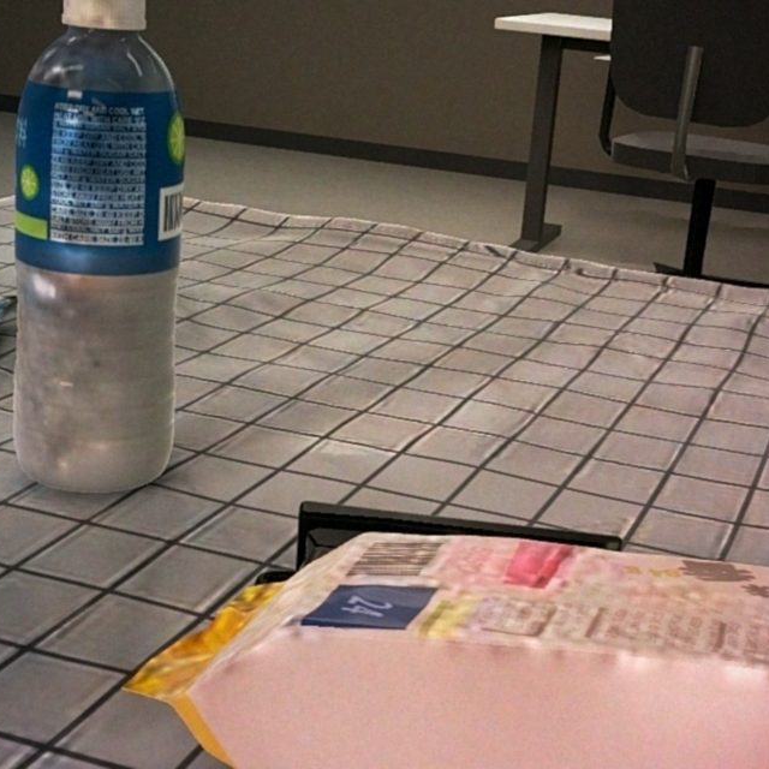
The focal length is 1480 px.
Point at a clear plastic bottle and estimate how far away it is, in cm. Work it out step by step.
Position in the image: (90, 279)
Opposite edges: (95, 492), (102, 29)
Apparent size = sqrt((102 - 95)^2 + (492 - 29)^2) = 463 px
True size ≈ 17.9 cm
Depth = focal length * true size / apparent size = 1480 * 17.9 / 463 = 57.2 cm
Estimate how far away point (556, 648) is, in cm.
38.7
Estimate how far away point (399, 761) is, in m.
0.394
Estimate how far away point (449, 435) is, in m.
0.704
